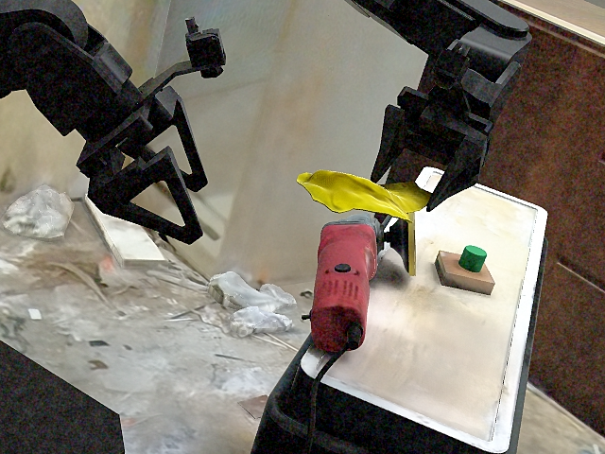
The depth of the crumpled wrapping at 262,322 is 230.9 cm.
The depth of the crumpled white wrappings at 235,288 is 238.9 cm.
The depth of the yellow cloth at 347,190 is 88.8 cm.
The depth of the crumpled plastic wrap at 24,218 is 245.6 cm.
The depth of the black cord at 313,410 is 87.8 cm.
The depth of point 497,281 is 124.8 cm.
The nearer to the camera, of the wooden block at 473,282 and point 51,444, is the wooden block at 473,282.
Along the camera's viewing axis, point 112,142 is 69.8 cm out.
